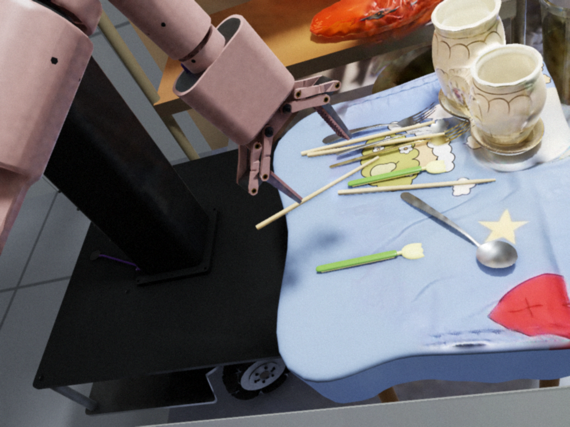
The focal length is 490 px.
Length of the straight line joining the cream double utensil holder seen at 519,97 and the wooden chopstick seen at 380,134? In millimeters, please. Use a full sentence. As the crow flies, the cream double utensil holder seen at 519,97 to the wooden chopstick seen at 380,134 is 226 millimetres.
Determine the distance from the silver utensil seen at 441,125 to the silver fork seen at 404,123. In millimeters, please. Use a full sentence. Going straight from the silver utensil seen at 441,125 to the silver fork seen at 404,123 covers 58 millimetres.
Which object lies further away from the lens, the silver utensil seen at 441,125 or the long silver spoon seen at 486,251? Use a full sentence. For the silver utensil seen at 441,125 versus the long silver spoon seen at 486,251, the deeper object is the silver utensil.
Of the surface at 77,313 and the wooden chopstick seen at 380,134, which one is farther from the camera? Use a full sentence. From the camera's viewpoint, the farther of the wooden chopstick seen at 380,134 and the surface at 77,313 is the surface at 77,313.
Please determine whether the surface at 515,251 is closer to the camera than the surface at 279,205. yes
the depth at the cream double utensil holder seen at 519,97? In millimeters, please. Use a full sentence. The cream double utensil holder seen at 519,97 sits 590 millimetres from the camera.
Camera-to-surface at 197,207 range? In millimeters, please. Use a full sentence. Seen from the camera, the surface at 197,207 lies at a depth of 1042 millimetres.
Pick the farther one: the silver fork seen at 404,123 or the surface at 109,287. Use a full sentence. Between the silver fork seen at 404,123 and the surface at 109,287, the object deeper in the scene is the surface at 109,287.
